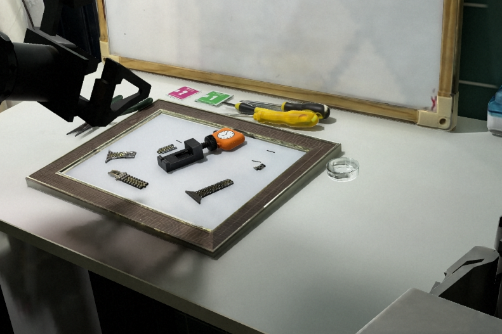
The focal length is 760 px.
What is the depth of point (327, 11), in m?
1.009
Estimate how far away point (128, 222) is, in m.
0.844
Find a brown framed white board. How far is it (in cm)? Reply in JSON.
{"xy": [296, 159], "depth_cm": 92.3}
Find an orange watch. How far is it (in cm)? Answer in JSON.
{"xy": [232, 140], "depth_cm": 96.3}
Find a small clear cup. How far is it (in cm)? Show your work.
Position in the image: (349, 166)
Opposite edges: (326, 169), (359, 169)
Apparent span = 359 − 326 = 33 px
Real span ≈ 3.7 cm
Depth = focal length × real span ÷ apparent span = 760 × 3.7 ÷ 33 = 85.2 cm
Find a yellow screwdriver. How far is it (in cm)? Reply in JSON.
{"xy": [306, 122], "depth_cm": 99.3}
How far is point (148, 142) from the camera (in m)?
1.013
